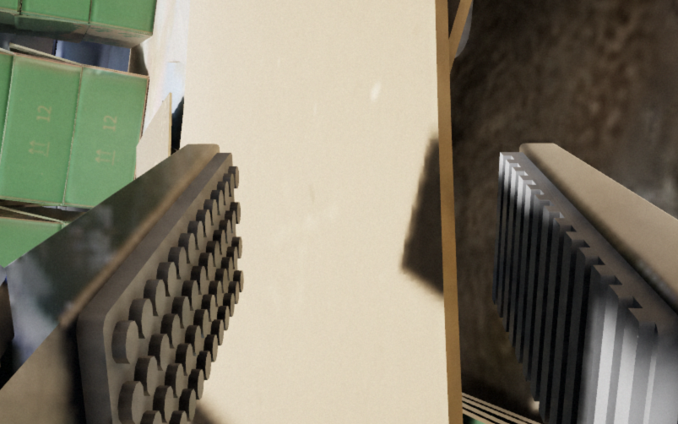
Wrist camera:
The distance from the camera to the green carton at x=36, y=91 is 0.95 metres.
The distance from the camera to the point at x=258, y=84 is 0.20 metres.
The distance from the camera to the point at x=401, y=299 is 0.13 metres.
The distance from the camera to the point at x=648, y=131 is 0.18 metres.
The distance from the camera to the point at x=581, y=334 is 0.06 metres.
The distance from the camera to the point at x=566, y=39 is 0.21 metres.
